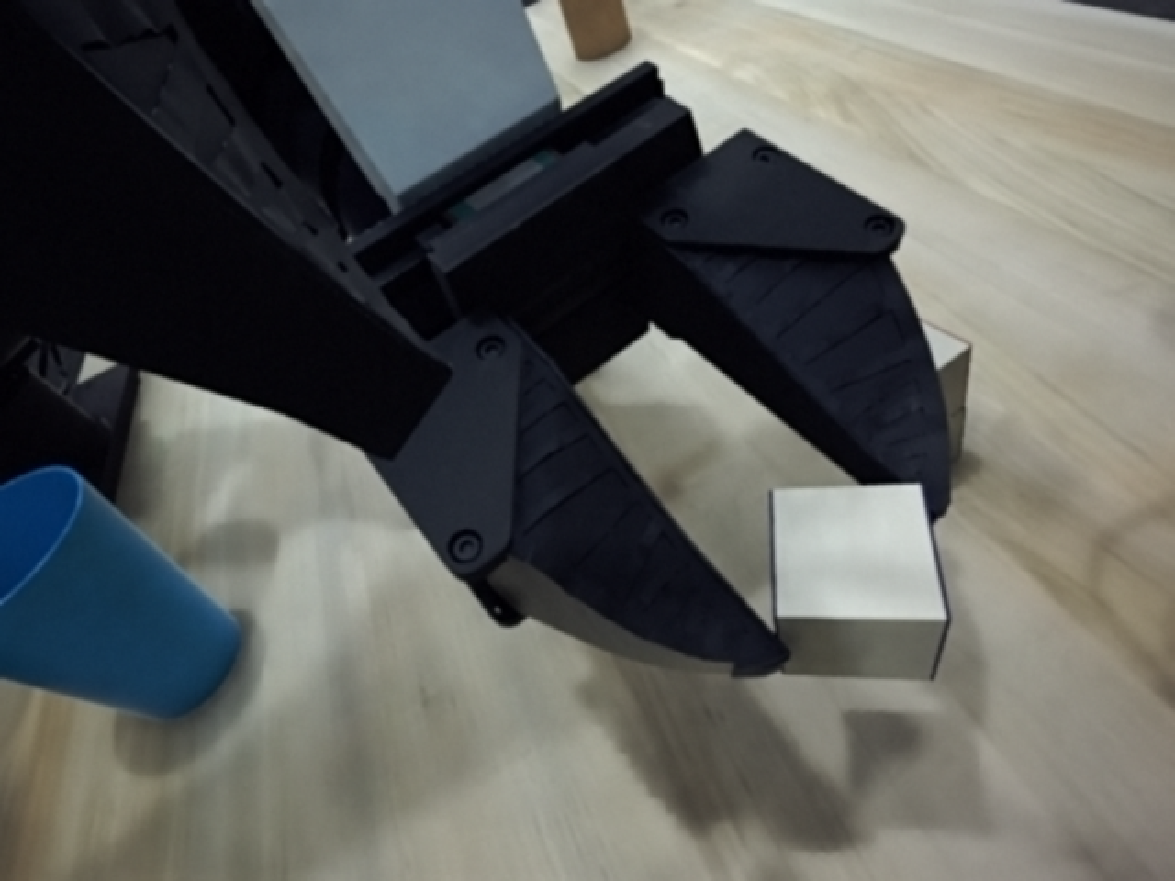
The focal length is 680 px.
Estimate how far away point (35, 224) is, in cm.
3.8
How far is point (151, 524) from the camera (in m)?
0.397
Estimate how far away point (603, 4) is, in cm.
61.7
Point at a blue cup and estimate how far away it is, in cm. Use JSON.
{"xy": [63, 608], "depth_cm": 23.4}
